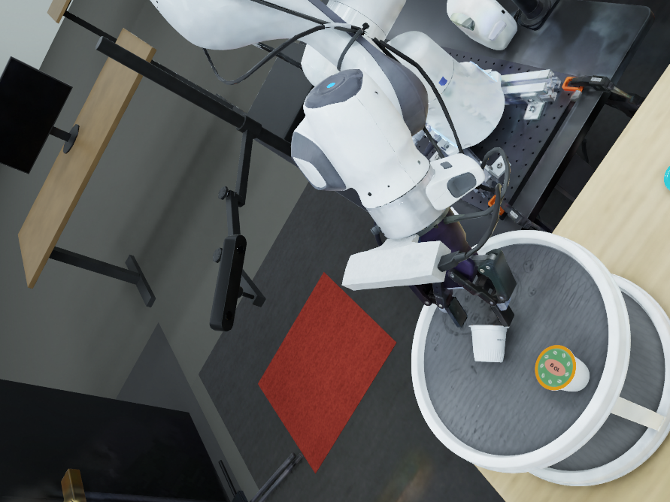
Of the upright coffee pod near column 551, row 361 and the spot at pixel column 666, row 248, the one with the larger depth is the spot at pixel column 666, row 248.
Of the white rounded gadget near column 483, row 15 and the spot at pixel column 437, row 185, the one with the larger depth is the white rounded gadget near column 483, row 15.
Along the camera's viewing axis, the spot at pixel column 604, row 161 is 95.9 cm out.
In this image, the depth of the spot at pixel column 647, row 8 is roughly 109.2 cm.
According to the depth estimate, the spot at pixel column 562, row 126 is 114.7 cm from the camera.
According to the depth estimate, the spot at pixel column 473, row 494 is 185.5 cm from the camera.
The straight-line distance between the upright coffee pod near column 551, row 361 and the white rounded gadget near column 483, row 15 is 86.6 cm.
